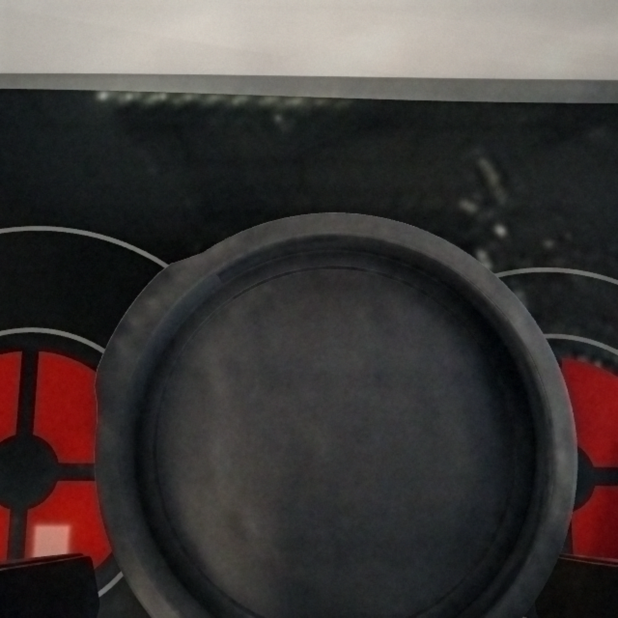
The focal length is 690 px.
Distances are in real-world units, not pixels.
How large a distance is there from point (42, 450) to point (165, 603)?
0.232 ft

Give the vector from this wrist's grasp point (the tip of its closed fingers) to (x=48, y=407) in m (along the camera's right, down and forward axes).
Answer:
(-0.058, -0.023, 0.035)

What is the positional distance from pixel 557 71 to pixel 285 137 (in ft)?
0.226

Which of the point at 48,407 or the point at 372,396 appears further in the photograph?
the point at 48,407

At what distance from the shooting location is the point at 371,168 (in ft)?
0.519

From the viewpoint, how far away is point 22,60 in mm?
167

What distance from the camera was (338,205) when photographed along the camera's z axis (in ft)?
0.514

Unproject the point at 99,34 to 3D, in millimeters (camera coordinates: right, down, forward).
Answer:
(-51, -67, 168)

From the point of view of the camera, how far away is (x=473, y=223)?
0.156m

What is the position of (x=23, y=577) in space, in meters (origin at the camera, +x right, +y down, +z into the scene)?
(-0.036, 0.034, 0.086)

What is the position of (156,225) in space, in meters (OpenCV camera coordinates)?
(-0.035, -0.019, 0.156)

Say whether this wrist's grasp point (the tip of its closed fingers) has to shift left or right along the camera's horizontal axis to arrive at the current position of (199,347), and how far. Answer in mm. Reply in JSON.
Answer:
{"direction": "left", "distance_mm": 18}

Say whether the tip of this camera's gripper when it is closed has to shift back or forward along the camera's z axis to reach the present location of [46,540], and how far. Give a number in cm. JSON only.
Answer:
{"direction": "forward", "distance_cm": 3.0}

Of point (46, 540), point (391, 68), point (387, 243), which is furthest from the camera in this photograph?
point (391, 68)

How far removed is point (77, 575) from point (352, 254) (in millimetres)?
64

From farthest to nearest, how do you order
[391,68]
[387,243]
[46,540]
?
1. [391,68]
2. [46,540]
3. [387,243]

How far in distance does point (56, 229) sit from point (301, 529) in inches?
3.71

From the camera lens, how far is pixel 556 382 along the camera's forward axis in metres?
0.094

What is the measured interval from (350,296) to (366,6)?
0.099 metres

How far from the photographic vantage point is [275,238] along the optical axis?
0.318 feet

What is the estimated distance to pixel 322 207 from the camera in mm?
157

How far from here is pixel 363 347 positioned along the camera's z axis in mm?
103

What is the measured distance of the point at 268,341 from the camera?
0.337 ft

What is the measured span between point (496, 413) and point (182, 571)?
0.166ft

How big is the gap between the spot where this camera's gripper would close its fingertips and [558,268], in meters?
0.087

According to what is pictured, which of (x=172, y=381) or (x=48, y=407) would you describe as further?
(x=48, y=407)

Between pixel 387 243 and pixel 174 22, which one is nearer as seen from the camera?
pixel 387 243
